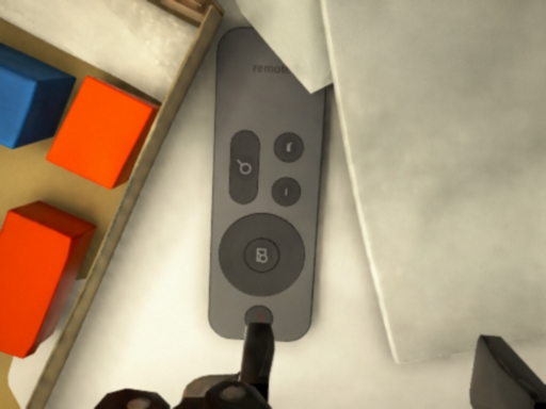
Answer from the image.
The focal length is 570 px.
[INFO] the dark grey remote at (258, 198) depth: 255 mm
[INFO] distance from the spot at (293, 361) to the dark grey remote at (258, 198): 84 mm
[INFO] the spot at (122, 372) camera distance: 278 mm
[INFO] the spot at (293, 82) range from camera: 246 mm
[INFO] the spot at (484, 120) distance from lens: 244 mm
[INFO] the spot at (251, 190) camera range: 254 mm
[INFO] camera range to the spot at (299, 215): 256 mm
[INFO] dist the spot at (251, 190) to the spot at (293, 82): 51 mm
